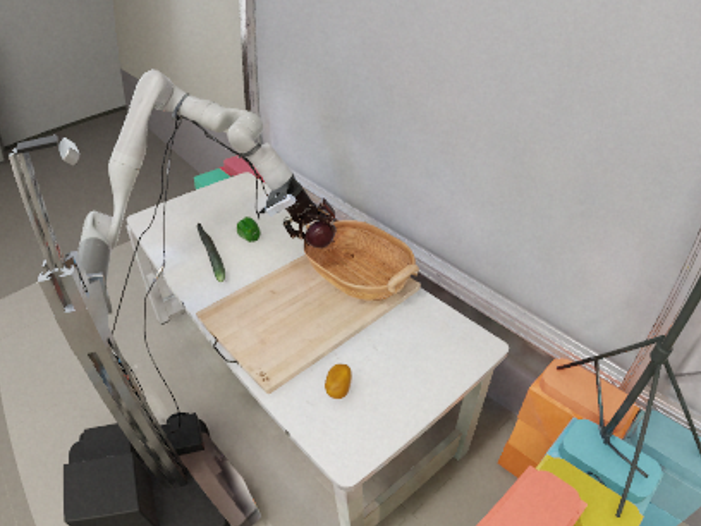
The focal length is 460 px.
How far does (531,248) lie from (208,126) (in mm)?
954

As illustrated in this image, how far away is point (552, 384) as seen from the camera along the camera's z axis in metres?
1.133

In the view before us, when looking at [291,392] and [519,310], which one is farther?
[519,310]

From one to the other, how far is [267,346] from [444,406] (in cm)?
47.4

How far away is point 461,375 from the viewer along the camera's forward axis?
1117mm

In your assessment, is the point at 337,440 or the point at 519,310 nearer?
the point at 337,440

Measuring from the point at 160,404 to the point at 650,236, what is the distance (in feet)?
5.771

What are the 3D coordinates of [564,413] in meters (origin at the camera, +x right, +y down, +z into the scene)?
(0.569, 0.419, 1.111)

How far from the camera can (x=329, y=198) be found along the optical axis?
6.274 ft

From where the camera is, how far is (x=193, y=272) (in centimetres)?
145.8

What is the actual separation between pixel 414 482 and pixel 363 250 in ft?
2.497

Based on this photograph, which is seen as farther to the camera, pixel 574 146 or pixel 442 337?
pixel 442 337

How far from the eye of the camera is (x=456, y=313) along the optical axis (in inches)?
51.09

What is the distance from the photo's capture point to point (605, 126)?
918mm

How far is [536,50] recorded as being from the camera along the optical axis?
97.1cm

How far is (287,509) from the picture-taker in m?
1.350

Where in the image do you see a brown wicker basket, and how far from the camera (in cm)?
[365,256], 147.1 cm

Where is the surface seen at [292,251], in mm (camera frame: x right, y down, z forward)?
(-194, -37, 1547)

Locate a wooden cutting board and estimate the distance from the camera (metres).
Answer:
[260, 324], 1.246 metres
